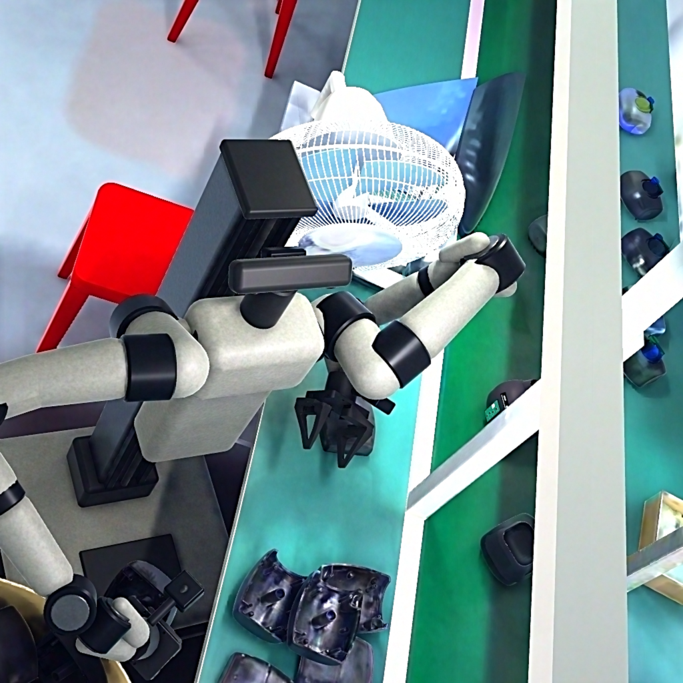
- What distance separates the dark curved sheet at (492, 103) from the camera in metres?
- 2.57 metres
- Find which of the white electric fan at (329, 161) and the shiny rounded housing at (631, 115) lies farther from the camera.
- the shiny rounded housing
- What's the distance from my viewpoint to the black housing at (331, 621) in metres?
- 1.59 metres
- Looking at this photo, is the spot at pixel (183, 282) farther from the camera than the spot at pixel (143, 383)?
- yep
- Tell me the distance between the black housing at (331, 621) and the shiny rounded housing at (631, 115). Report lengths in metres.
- 1.74 metres
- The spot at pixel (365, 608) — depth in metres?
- 1.73 metres
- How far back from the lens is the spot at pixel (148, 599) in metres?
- 1.55 metres
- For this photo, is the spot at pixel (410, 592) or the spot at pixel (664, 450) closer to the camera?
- the spot at pixel (410, 592)
